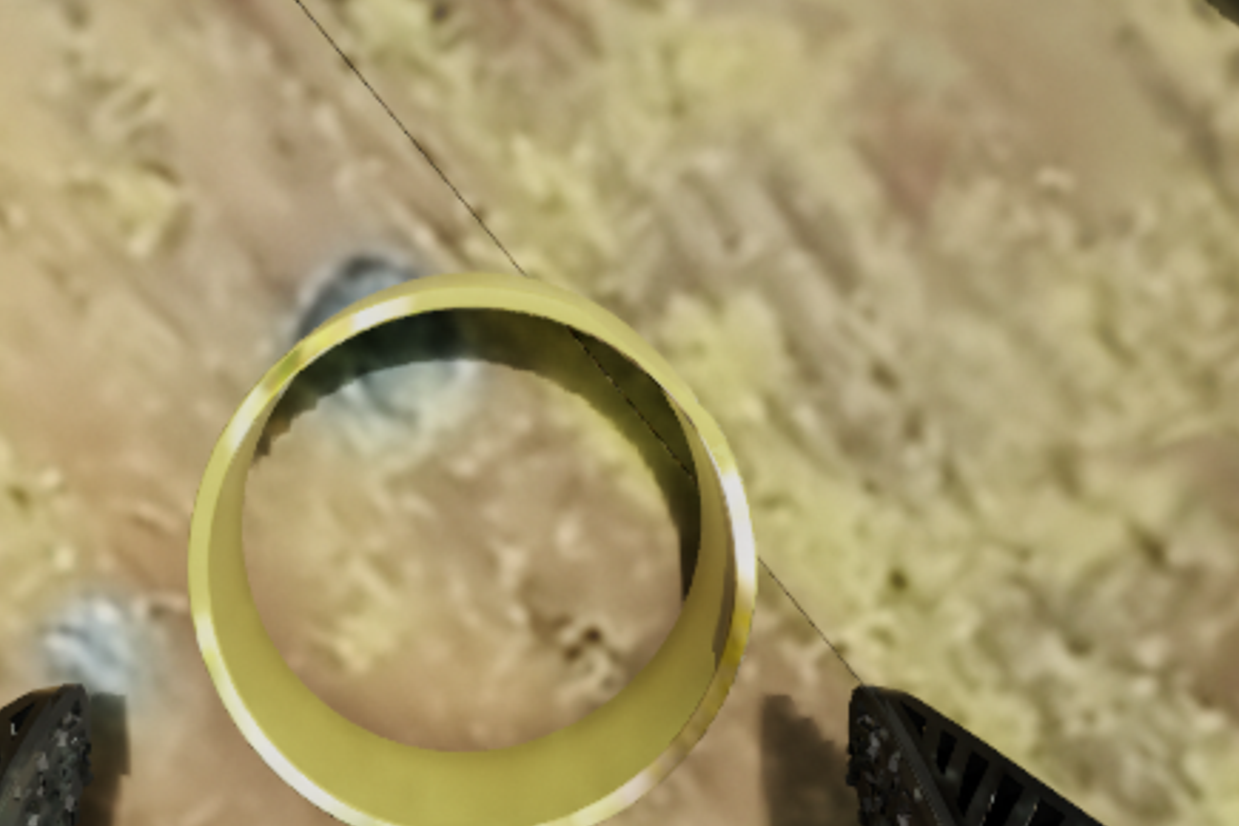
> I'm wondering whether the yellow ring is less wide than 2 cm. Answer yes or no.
no
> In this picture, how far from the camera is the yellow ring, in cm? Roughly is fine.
14 cm
